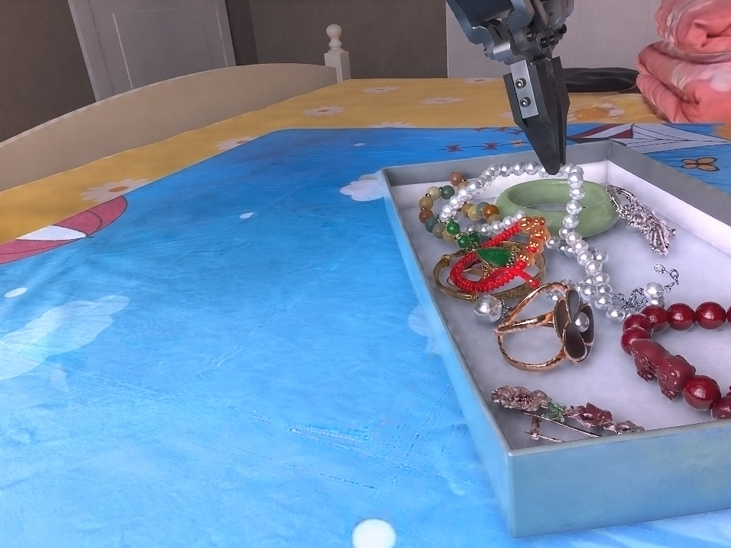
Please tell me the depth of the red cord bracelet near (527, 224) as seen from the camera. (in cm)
~32.5 cm
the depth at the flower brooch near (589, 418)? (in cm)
~19.7 cm
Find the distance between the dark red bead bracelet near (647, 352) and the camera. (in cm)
~21.8 cm
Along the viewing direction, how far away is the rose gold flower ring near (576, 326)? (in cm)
~23.2 cm
